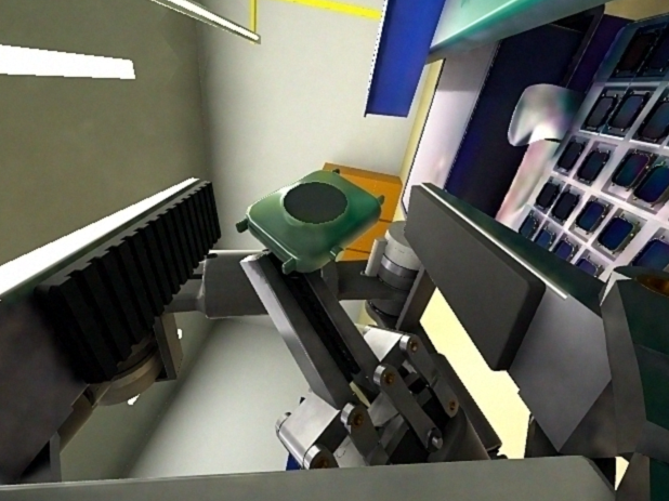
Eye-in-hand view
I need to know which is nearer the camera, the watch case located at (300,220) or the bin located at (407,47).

The watch case is the nearer one.

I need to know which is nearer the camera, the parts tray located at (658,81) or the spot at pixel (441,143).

The parts tray located at (658,81) is the nearer one.

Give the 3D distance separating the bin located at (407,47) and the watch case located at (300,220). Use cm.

About 41.0 centimeters, straight-line.

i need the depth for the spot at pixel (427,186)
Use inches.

Looks like 3.7 inches.

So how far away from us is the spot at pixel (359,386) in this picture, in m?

Approximately 0.141 meters.

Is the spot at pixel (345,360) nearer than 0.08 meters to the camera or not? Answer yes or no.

No

